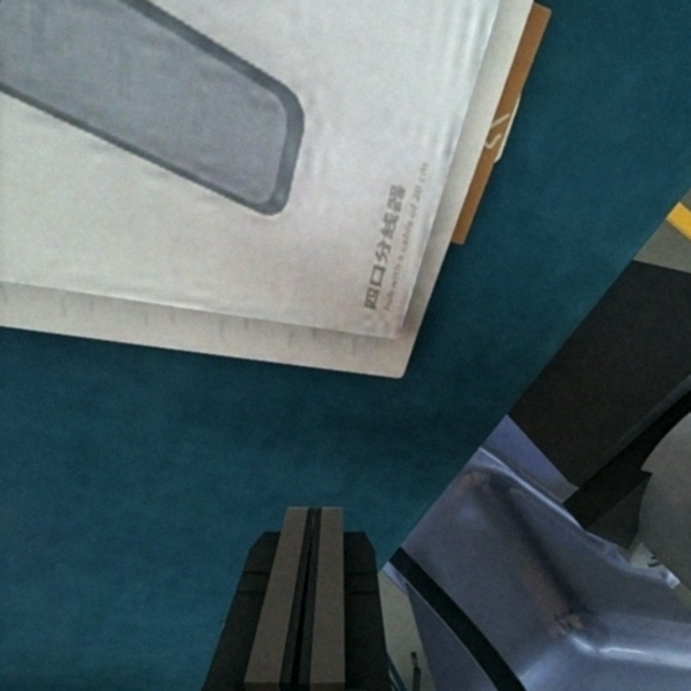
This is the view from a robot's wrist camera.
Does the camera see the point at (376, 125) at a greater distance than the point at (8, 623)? nope
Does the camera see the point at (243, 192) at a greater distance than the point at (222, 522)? nope
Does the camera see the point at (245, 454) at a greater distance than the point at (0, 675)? nope
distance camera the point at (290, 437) 161 millimeters
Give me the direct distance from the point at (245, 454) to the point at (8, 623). 179 millimeters
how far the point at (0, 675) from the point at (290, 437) 252 millimeters
